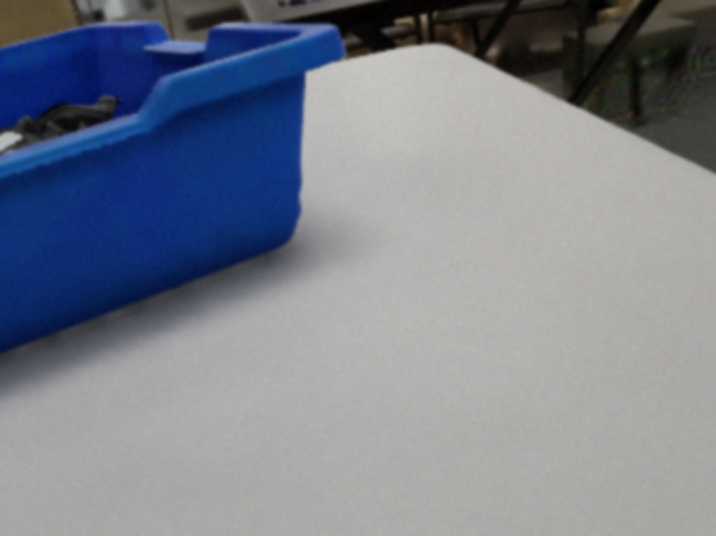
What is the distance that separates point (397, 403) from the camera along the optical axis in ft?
0.710

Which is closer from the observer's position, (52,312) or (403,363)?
(403,363)

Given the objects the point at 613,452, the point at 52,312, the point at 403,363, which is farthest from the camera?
the point at 52,312

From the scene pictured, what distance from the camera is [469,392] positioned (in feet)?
0.713

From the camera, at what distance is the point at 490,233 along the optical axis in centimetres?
31.0

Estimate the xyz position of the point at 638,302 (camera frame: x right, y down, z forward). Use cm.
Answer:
(7.7, 1.0, 25.0)

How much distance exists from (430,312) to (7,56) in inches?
14.75

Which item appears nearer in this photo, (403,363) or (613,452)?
(613,452)

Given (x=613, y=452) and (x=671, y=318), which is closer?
(x=613, y=452)

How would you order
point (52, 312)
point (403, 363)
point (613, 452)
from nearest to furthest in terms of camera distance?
point (613, 452) → point (403, 363) → point (52, 312)

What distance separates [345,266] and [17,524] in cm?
15.3

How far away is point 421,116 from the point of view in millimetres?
477

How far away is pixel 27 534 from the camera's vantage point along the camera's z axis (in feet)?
0.594

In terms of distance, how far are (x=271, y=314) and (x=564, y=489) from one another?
12.2cm

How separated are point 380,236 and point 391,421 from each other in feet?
0.411

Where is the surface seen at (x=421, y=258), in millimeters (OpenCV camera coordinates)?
(21, -3, 298)

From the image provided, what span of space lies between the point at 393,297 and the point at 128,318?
9.4 centimetres

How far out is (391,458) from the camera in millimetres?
195

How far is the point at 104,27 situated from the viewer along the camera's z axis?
498 millimetres

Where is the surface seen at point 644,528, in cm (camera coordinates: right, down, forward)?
(5.3, 5.0, 16.8)

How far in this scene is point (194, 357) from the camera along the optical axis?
252mm

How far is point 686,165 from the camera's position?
34.4 cm
